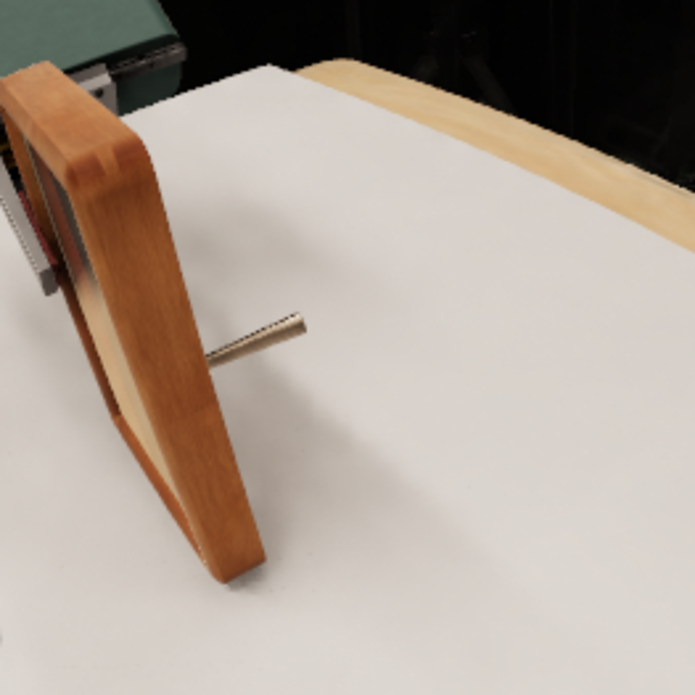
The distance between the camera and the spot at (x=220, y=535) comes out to 28.5 centimetres.
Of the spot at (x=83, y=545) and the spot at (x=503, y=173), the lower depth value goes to the spot at (x=83, y=545).
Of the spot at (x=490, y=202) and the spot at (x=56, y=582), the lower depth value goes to the spot at (x=56, y=582).
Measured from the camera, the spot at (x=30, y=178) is 29.9 centimetres away.
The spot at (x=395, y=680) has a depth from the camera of 26.7 centimetres.
